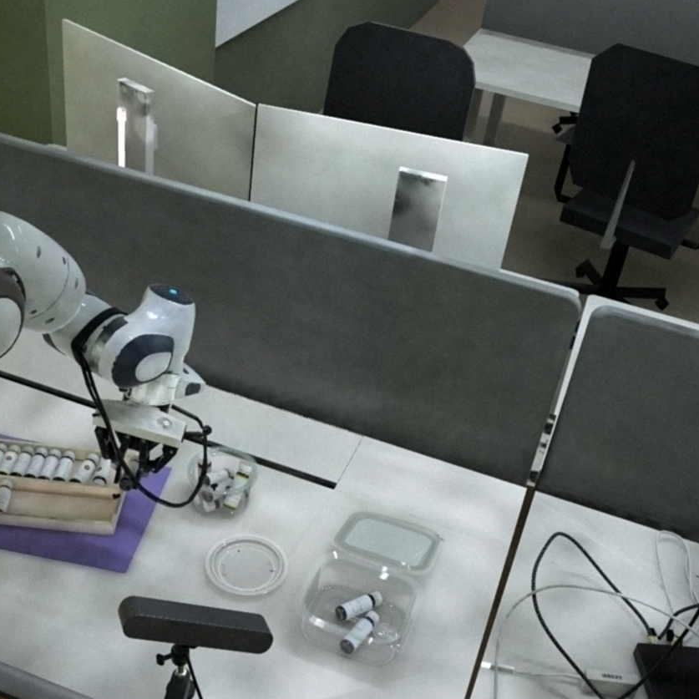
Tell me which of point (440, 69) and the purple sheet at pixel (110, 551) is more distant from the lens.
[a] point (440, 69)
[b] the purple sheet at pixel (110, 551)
a
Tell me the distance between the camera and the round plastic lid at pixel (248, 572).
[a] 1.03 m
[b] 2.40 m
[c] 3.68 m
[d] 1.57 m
d
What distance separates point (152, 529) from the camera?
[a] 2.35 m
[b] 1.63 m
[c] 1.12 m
b
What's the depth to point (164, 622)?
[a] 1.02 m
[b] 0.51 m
a
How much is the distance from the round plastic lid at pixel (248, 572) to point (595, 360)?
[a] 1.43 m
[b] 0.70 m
b
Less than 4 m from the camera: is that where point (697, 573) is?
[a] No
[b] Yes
b
